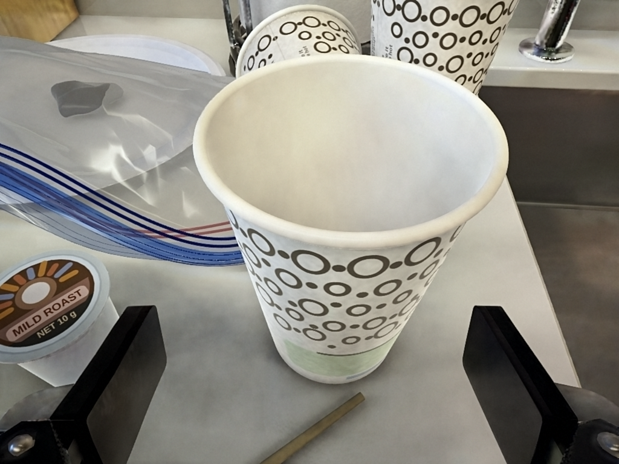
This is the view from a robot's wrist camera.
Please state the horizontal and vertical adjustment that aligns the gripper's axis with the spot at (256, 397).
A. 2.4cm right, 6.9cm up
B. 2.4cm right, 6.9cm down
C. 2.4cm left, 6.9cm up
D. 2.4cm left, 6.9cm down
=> D. 2.4cm left, 6.9cm down
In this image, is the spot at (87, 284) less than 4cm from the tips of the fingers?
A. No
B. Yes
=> A. No
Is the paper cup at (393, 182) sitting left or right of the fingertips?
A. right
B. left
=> A. right
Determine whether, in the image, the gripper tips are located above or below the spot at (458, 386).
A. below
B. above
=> B. above
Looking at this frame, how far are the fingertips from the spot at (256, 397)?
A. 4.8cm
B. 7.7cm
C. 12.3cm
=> B. 7.7cm
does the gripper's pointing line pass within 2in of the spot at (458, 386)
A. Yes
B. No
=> B. No
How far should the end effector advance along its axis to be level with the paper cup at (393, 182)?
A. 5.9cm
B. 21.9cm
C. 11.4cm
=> A. 5.9cm
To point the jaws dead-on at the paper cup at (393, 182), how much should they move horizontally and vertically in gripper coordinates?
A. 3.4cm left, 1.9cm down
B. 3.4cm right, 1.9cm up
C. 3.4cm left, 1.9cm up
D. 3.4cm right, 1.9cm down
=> B. 3.4cm right, 1.9cm up
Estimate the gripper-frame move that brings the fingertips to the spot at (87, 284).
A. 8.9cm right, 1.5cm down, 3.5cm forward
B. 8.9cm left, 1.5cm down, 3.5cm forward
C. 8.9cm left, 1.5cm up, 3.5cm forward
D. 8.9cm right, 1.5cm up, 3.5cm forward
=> B. 8.9cm left, 1.5cm down, 3.5cm forward
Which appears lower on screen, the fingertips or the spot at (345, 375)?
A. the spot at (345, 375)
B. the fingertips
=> A. the spot at (345, 375)
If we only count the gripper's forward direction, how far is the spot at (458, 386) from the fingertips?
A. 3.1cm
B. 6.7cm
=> A. 3.1cm
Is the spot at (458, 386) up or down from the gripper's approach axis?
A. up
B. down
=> B. down
